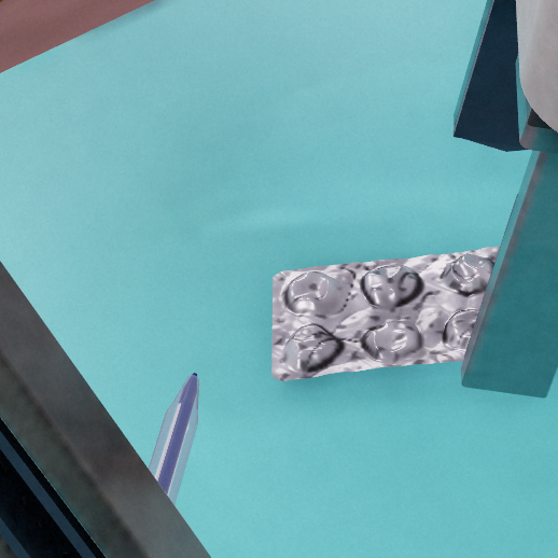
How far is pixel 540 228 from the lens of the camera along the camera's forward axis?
603 millimetres

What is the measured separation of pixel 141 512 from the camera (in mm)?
475

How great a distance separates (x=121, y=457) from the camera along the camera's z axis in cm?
47.9

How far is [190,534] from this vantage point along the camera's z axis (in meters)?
0.49

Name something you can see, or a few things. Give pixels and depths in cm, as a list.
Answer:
- silver tablet blister strip (451,291): 69.9 cm
- blue pen (184,410): 53.2 cm

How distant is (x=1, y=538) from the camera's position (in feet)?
1.56
